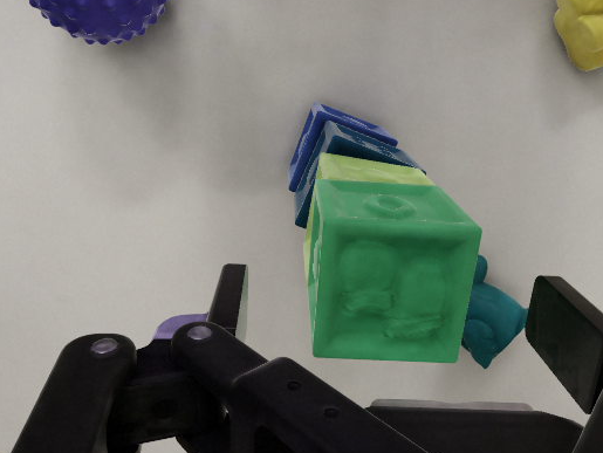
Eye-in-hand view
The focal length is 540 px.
- the depth at the green cube located at 363,249?
- About 18.2 cm
- At what distance from the camera does the yellow toy located at 600,20 appear?
- About 32.9 cm
- Is the surface at 417,4 nearer the camera than the dark blue block located at 340,142, or is it the reverse?
- The dark blue block located at 340,142
